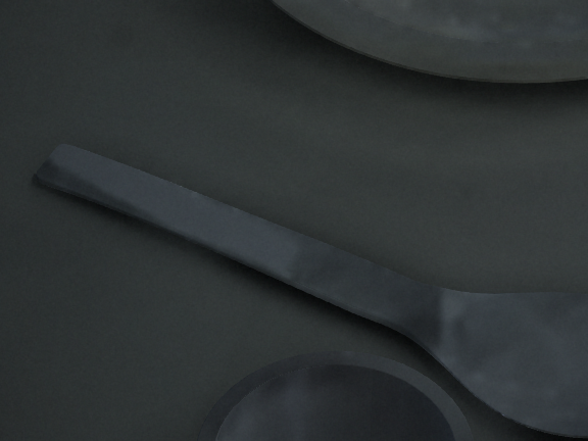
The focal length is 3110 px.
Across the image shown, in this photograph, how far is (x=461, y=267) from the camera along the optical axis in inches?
25.13

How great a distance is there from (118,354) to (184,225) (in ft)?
0.111

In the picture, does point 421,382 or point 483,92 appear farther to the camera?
point 483,92

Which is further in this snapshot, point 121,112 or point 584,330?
point 121,112

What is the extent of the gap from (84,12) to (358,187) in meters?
0.081

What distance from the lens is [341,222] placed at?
0.647 m

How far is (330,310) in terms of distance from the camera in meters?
0.631

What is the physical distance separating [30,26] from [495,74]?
0.107 m

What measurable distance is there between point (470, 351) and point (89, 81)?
0.114 meters

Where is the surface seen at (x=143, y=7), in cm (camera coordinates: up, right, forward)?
(4.7, -3.4, 69.2)

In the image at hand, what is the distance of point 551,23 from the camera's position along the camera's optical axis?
682mm

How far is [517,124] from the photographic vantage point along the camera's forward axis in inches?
26.22

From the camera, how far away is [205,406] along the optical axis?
2.016 feet

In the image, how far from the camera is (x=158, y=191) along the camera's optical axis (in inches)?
25.54

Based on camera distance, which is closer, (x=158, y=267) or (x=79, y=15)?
(x=158, y=267)

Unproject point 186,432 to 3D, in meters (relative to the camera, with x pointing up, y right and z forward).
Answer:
(-0.042, -0.021, 0.610)

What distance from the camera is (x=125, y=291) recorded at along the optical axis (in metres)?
0.635
